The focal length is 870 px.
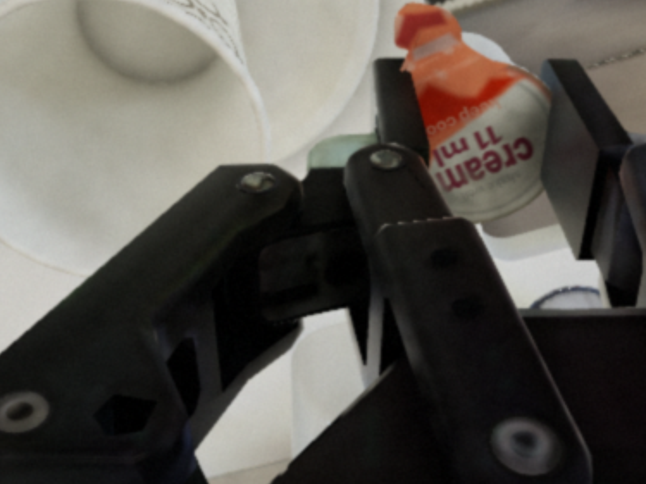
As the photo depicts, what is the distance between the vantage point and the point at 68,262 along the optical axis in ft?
0.834

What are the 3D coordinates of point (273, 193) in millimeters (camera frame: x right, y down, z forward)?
(-7, -7, 118)

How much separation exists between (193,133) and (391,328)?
0.682 ft

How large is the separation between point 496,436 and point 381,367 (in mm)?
34

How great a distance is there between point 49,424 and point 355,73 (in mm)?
262

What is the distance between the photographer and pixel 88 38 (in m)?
0.323

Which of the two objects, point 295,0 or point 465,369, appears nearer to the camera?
point 465,369

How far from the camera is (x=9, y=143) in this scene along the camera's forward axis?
0.262 metres

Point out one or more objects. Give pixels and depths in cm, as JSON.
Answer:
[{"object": "paper cup", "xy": [123, 109], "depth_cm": 31.6}]

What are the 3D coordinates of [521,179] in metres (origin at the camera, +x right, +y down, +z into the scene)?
(0.038, -0.012, 0.168)

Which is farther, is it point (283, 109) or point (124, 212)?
point (283, 109)

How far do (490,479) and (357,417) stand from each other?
0.75 inches

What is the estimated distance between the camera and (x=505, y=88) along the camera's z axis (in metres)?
0.158

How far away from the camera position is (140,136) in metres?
0.307

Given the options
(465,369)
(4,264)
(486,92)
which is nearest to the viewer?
(465,369)

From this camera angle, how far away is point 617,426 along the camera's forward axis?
8.7 cm

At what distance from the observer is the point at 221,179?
0.121 meters

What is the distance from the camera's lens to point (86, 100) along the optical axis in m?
0.308
